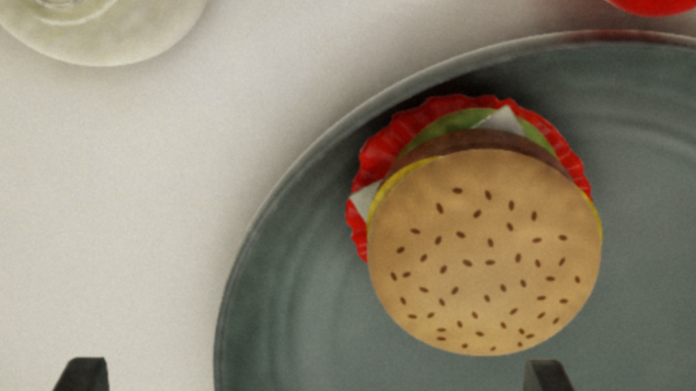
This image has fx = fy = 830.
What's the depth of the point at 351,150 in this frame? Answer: 28.2cm
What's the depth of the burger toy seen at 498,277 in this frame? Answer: 23.0cm
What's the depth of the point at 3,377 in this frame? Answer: 34.3cm
